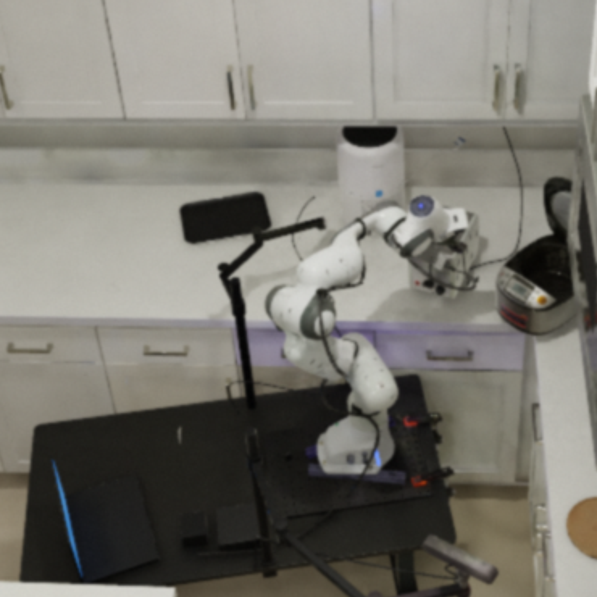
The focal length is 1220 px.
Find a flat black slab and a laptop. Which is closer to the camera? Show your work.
Flat black slab: pixel (223, 218), depth ≈ 416.7 cm
Laptop: pixel (110, 528), depth ≈ 341.3 cm
Compare the depths: 341.3 < 416.7
Answer: laptop
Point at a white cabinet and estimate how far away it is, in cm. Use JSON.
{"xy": [430, 65], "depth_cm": 357.5}
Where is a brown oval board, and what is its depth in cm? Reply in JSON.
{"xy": [591, 517], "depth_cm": 314.9}
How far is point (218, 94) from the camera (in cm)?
368.9
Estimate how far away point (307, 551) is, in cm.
281.2
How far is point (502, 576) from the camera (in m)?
4.076
